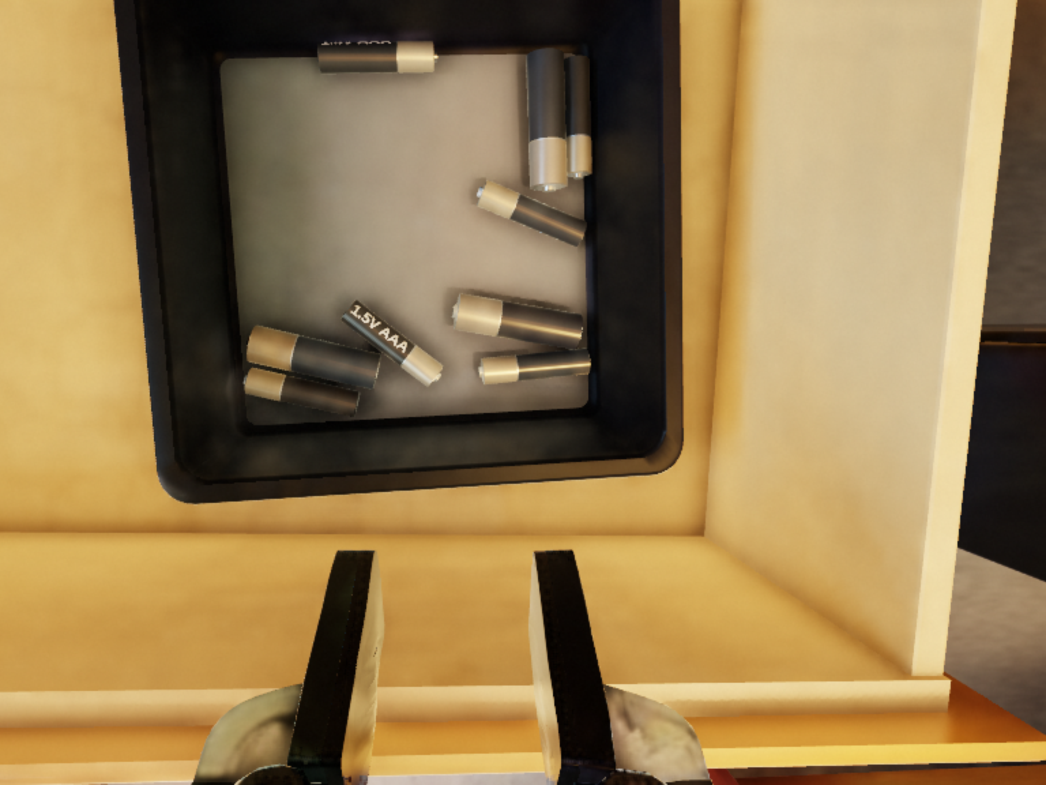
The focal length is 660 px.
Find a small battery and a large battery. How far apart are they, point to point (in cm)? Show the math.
Small battery: pixel (520, 213), depth ≈ 24.6 cm
Large battery: pixel (482, 320), depth ≈ 24.5 cm
Difference in the image plane ≈ 4.3 cm
Depth difference = 24.6 − 24.5 = 0.1 cm
Distance = √(difference in the image plane² + depth difference²) = √(4.3² + 0.1²) = 4.3 cm
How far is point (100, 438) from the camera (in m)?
0.255
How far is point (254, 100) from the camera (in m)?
0.244
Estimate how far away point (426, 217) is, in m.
0.253
